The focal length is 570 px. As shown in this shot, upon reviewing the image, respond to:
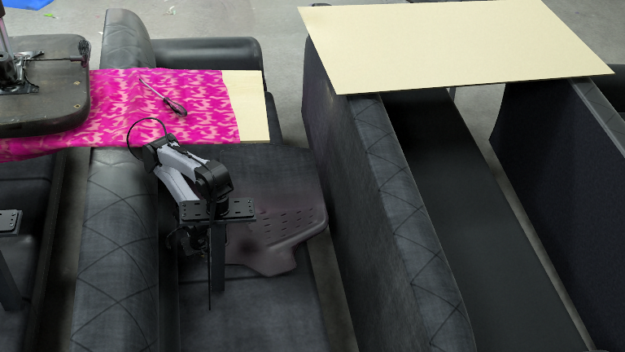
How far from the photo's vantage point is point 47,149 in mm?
1714

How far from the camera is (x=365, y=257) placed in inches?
75.34

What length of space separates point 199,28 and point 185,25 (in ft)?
0.309

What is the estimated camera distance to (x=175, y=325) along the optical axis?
5.407ft

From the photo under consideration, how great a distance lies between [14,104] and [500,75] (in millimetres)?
1715

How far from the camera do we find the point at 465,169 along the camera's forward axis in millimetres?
2400

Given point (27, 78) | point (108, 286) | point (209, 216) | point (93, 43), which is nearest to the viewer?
point (108, 286)

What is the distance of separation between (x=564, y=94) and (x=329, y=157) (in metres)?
1.003

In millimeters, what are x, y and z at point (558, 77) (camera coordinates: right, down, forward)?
(975, -388, 2246)

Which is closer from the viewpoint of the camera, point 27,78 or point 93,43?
point 27,78

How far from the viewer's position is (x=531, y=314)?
6.313ft

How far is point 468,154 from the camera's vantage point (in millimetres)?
2468

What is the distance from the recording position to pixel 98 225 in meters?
1.538

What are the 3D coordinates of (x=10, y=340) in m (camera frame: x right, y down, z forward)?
(-0.893, 0.484, 1.675)

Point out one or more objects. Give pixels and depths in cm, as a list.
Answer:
- screwdriver (173,106): 184.7 cm
- chair tilt mechanism (9,84): 174.6 cm

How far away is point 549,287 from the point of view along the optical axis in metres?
2.015

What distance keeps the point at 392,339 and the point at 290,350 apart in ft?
1.034

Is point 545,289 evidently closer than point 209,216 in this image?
No
